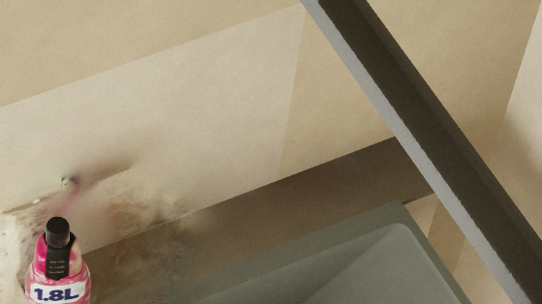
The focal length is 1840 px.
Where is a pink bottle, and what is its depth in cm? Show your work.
Location: (47, 274)
Endpoints: (25, 279), (89, 279)
Apparent size = 89 - 25 = 64 px
Physical size ≈ 11.6 cm
Depth = focal length × physical size / apparent size = 1840 × 11.6 / 64 = 333.5 cm
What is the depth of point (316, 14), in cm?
176.9
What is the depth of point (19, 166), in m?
3.174
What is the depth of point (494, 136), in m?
3.894
